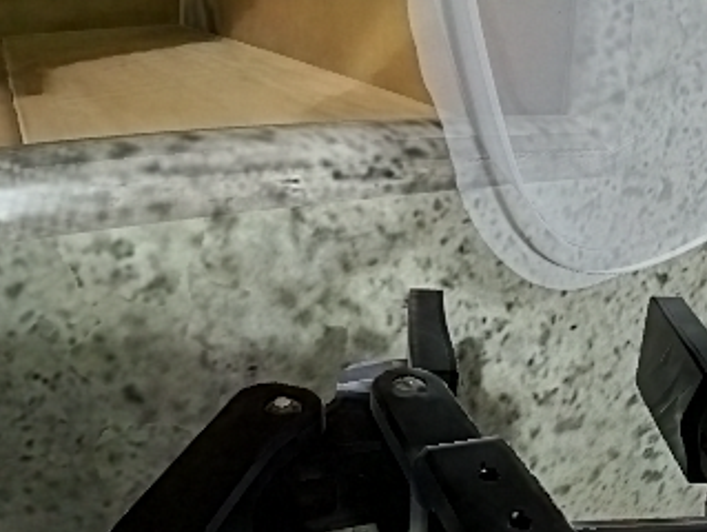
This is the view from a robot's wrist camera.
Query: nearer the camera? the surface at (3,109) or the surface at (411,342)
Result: The surface at (411,342)
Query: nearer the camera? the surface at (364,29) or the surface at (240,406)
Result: The surface at (240,406)
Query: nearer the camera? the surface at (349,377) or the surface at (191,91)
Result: The surface at (349,377)
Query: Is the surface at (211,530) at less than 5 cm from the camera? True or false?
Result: False
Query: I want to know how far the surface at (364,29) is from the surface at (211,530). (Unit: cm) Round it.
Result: 45 cm
